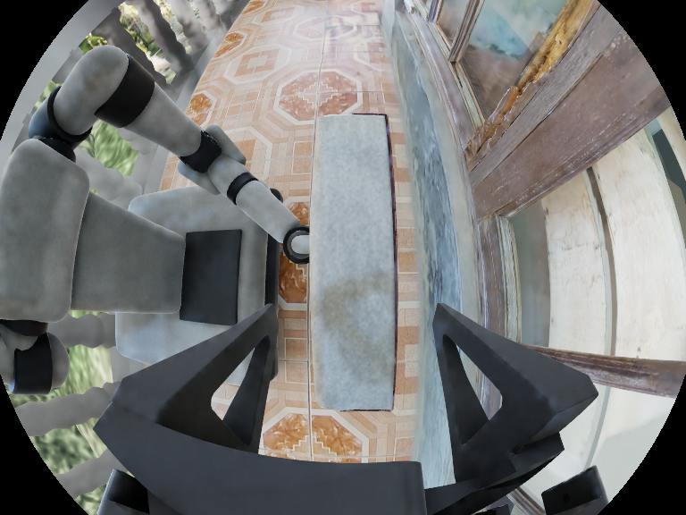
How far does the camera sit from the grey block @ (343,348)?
12.7 centimeters.

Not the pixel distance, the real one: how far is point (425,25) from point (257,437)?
85.9 centimeters.

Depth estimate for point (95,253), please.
22.5 centimeters.

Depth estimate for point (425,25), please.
45.7 centimeters.

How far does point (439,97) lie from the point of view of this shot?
49.3 centimeters.

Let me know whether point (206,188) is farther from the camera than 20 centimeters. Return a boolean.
True

